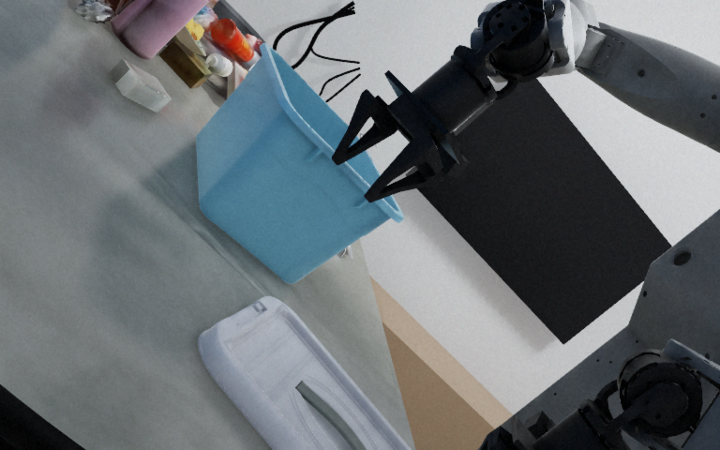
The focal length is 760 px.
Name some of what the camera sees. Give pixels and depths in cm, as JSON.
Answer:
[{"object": "light blue storage box", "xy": [262, 139], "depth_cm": 86.7}, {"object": "white carton", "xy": [128, 85], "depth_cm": 96.6}, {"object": "white box lid", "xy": [266, 352], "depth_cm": 73.1}]

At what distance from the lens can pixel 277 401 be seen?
0.675m

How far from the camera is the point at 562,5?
78.8 cm

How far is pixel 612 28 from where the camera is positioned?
3.840 feet

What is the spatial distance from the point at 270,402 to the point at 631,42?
0.824 meters

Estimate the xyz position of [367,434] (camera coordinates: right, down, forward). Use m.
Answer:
(0.007, 0.216, 0.786)

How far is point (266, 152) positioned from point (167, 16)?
0.392 meters

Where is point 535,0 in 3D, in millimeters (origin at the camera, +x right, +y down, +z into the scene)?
(171, -218, 743)

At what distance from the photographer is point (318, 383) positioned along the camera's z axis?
2.551ft

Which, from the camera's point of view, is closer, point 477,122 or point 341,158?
point 341,158

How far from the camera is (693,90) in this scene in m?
1.125

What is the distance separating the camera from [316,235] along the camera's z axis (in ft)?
3.031

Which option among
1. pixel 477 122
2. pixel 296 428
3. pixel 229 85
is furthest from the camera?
pixel 477 122

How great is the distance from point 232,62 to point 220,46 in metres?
0.066

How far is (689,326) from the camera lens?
0.941m

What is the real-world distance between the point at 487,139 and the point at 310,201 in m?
1.829

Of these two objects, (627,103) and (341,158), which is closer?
(341,158)

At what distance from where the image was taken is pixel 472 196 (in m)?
2.709
